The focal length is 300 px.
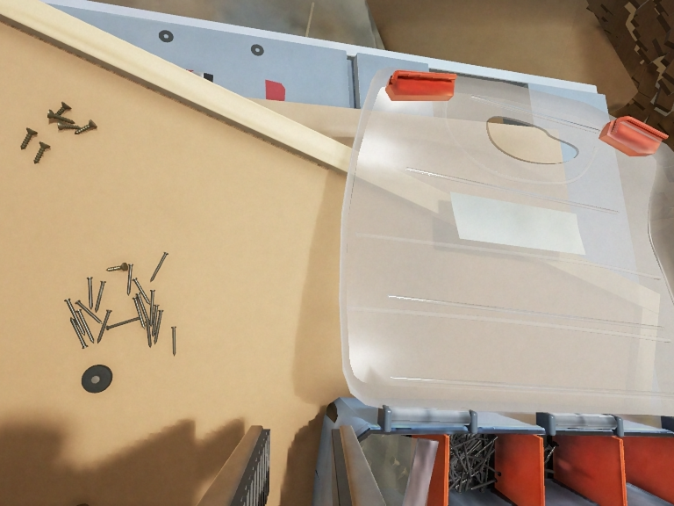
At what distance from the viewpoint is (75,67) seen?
17.8cm

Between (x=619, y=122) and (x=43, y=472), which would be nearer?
(x=43, y=472)

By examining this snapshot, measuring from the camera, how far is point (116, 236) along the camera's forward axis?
17.3 centimetres

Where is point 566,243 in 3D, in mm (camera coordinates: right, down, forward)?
(179, -8, 251)

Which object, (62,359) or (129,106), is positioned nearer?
(62,359)

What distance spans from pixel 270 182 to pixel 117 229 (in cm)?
10.1

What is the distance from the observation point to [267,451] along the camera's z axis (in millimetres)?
97

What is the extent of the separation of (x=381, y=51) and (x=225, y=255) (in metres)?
0.265

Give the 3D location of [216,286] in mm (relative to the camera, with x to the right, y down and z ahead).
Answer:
(-80, 22, 187)

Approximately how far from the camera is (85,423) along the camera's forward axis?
0.156m

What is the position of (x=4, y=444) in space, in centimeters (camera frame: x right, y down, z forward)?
(-17.7, 10.1, 14.4)

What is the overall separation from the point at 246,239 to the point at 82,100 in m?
0.134

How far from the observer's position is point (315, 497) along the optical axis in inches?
7.12

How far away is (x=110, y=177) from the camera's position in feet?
0.578

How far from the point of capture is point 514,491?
186 millimetres

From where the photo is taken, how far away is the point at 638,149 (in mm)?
261

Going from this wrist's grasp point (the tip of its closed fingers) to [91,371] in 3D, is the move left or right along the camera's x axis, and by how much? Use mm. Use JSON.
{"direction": "left", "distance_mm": 126}

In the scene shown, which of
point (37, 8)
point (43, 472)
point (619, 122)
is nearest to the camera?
point (43, 472)

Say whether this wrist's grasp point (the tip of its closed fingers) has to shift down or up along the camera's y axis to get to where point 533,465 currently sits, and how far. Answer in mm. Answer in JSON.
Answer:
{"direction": "down", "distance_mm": 48}

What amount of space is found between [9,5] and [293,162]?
19.2 cm

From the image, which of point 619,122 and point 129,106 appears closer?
point 129,106

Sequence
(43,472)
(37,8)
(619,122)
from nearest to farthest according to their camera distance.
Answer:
1. (43,472)
2. (37,8)
3. (619,122)

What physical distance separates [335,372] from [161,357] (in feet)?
0.364

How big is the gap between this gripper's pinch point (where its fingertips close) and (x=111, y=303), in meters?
0.145

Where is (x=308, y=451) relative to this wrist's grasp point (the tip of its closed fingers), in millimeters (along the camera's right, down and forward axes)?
(-7, 56, 89)

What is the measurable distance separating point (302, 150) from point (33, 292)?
0.183 m

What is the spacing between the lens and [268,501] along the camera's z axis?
180 mm
